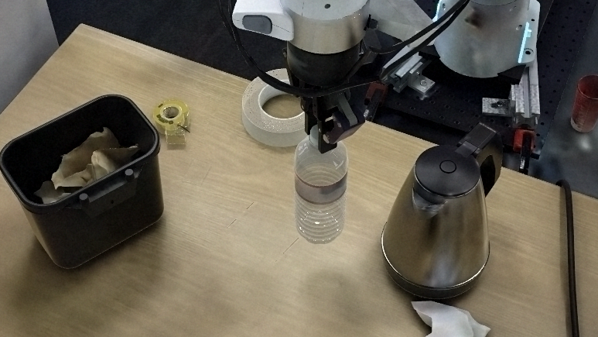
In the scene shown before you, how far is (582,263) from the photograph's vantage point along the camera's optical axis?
4.282ft

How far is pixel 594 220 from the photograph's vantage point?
4.426 feet

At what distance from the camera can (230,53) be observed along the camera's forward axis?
274.2cm

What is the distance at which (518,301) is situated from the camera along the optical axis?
126.9 cm

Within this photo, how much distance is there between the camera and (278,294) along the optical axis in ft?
4.20

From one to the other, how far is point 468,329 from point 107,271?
1.576 ft

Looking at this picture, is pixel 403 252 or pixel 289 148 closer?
pixel 403 252

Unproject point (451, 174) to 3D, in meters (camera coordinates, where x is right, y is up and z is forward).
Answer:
(0.181, -0.007, 1.159)

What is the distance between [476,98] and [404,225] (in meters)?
0.47

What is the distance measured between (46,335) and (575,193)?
0.75 metres

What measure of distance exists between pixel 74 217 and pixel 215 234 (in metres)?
0.21

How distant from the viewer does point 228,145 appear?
1.44 metres

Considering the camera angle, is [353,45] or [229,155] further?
[229,155]

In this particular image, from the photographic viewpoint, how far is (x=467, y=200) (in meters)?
1.16

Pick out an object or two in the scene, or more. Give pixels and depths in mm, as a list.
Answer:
- black cord [572,283]: 1259 mm
- clear water bottle [319,171]: 1120 mm
- black bin [71,234]: 1238 mm

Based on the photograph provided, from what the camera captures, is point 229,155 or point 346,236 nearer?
point 346,236

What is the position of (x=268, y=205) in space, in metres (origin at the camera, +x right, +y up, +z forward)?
(-0.044, -0.052, 1.373)

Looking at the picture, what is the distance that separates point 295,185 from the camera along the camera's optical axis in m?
1.18
